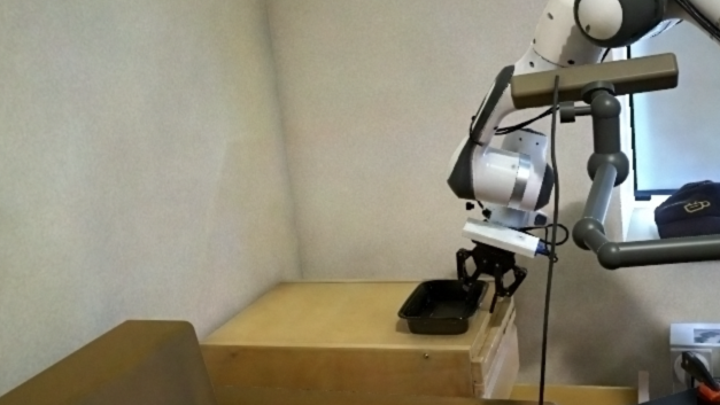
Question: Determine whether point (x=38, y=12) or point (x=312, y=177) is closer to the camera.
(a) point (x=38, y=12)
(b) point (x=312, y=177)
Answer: a

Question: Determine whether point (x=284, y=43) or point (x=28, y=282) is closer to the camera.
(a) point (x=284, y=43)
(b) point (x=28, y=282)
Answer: b

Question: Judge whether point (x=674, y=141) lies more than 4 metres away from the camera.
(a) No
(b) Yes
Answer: a

